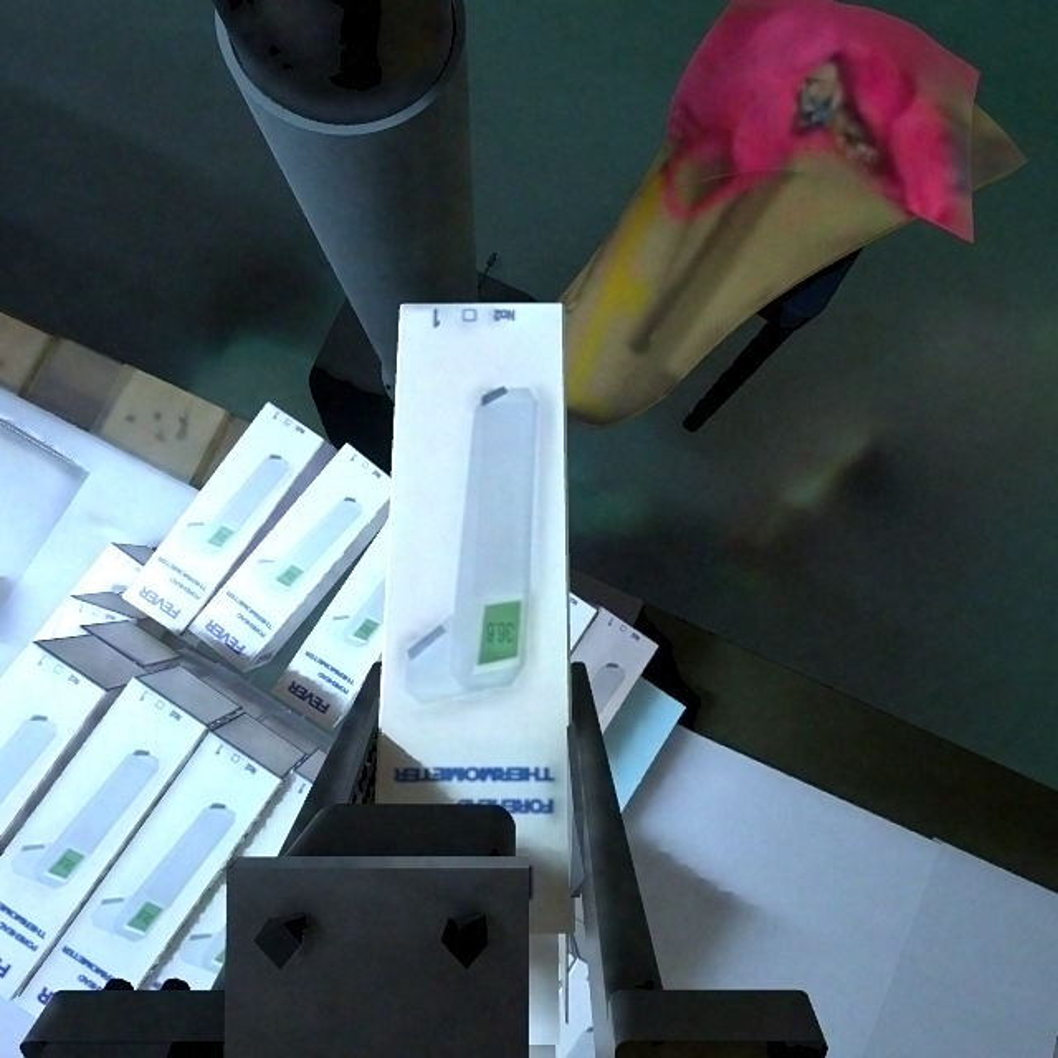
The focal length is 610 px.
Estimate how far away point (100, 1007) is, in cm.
8.1
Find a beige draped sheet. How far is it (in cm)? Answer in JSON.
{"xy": [724, 227], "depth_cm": 74.8}
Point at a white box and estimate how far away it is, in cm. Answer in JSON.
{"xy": [136, 638], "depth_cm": 36.8}
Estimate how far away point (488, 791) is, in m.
0.139
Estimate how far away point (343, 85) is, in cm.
39.9
